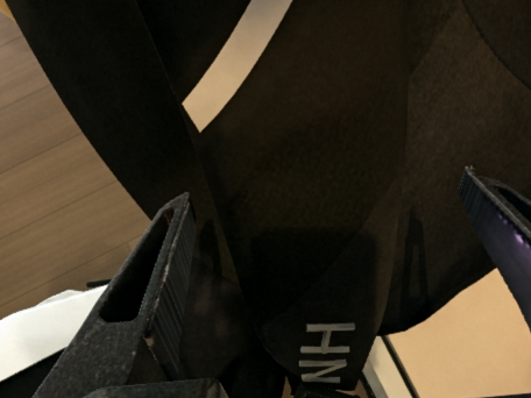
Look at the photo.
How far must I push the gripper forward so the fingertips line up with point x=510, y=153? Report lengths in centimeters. 6
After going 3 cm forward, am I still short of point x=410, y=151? Yes.
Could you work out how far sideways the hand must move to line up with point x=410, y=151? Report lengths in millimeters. right 44
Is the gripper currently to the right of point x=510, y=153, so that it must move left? No.
